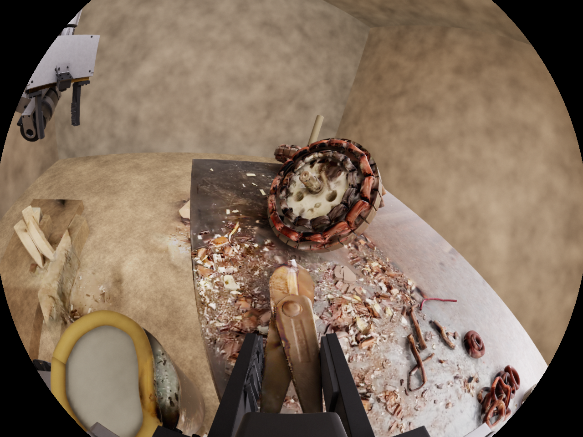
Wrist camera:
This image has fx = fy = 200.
I want to know how far the yellow oval ring at <123, 324> is from the reddish-brown coil at <473, 341>. [centimetres] -> 64.6 centimetres.
From the camera, how far is the spot at pixel <335, 436>? [centimetres] -> 2.3 centimetres.
what is distance of the spot at pixel <131, 371> to the camera
[centimetres] -> 25.3 centimetres.
what depth is the pliers at <294, 286> at
[centimetres] -> 16.6 centimetres.
Looking at this photo, what's the depth of the spot at pixel <305, 394>? [centimetres] -> 8.8 centimetres.
Compute the depth of the reddish-brown coil at <473, 341> in camera coordinates. [centimetres] -> 15.9 centimetres.
How far off is the yellow oval ring at <123, 324> from whoever took this picture? [centimetres] -> 30.7 centimetres.
What is the depth value of the spot at pixel <272, 409>? [centimetres] -> 8.0 centimetres.
